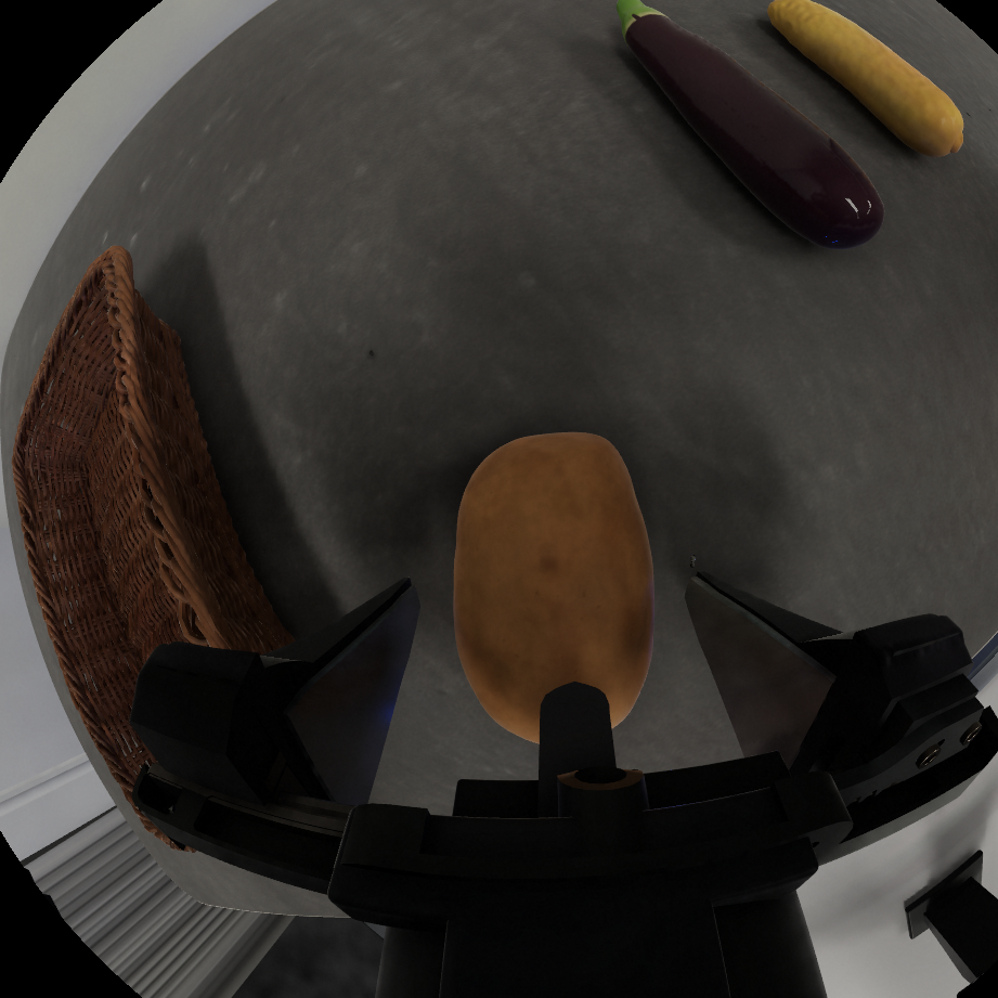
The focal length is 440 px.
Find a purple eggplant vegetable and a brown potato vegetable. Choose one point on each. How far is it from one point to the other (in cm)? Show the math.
Purple eggplant vegetable: at (701, 77), depth ≈ 10.6 cm
Brown potato vegetable: at (562, 580), depth ≈ 9.5 cm
Difference across the image ≈ 19.4 cm
Depth difference = 10.6 - 9.5 = 1.1 cm
Straight-line distance = √(difference across the image² + depth difference²) = √(19.4² + 1.1²) = 19.4 cm
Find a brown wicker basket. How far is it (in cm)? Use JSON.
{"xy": [221, 607], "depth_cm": 13.0}
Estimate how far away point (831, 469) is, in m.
0.139
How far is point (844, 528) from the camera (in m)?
0.140
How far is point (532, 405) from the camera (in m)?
0.152
